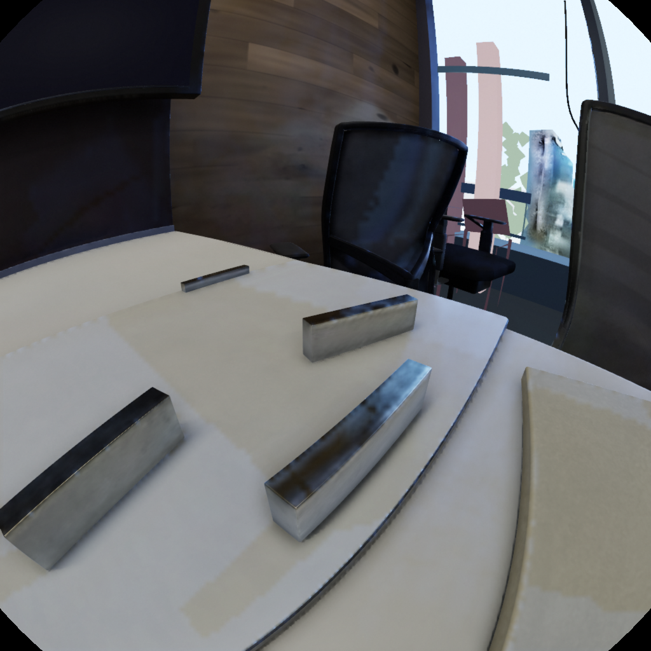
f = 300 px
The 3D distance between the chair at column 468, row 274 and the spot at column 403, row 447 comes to 114.0 centimetres.
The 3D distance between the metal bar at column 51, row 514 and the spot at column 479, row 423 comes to 12.8 centimetres.
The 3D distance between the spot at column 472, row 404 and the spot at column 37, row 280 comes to 51.2 centimetres.
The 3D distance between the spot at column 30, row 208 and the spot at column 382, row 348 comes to 68.5 centimetres.
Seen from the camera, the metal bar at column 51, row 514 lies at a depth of 3.4 centimetres.
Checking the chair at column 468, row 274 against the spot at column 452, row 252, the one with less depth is the chair at column 468, row 274.
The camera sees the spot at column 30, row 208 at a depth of 34.4 centimetres.
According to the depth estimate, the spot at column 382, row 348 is 12.9 centimetres from the camera.
